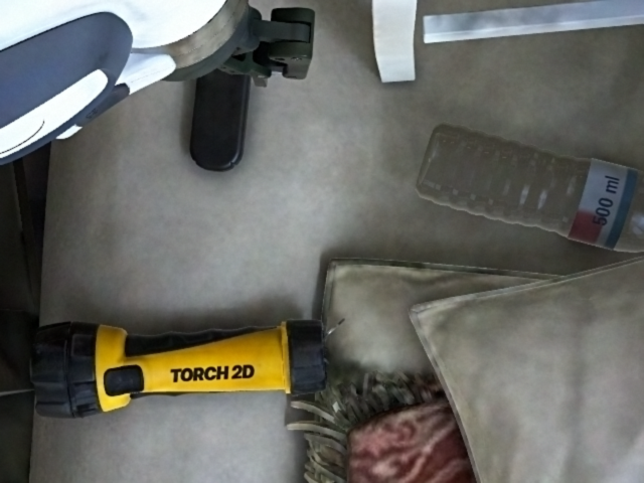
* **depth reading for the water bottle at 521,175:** 36 inches.
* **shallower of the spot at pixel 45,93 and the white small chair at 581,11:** The spot at pixel 45,93.
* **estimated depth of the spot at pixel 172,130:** 37 inches.
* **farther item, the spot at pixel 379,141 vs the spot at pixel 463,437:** The spot at pixel 379,141.
